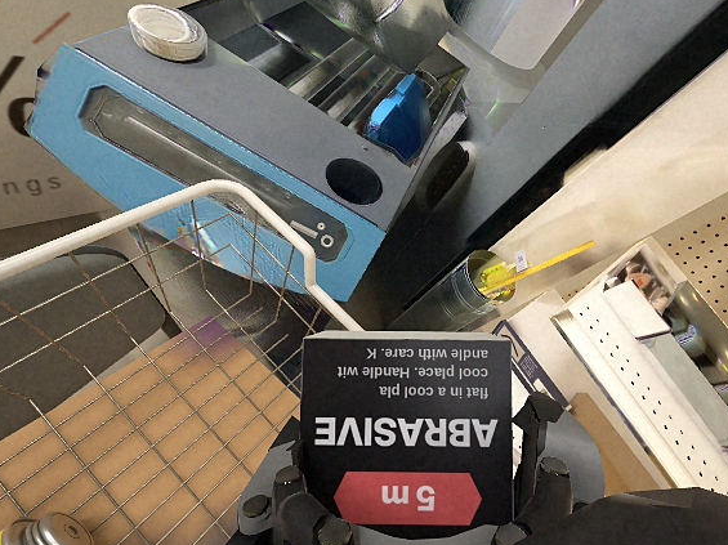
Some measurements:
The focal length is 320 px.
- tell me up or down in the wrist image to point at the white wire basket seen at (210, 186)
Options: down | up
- up
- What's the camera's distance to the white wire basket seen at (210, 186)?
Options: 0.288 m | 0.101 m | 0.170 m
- 0.288 m
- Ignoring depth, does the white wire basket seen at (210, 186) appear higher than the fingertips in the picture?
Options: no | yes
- yes
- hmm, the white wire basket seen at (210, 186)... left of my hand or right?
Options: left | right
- left
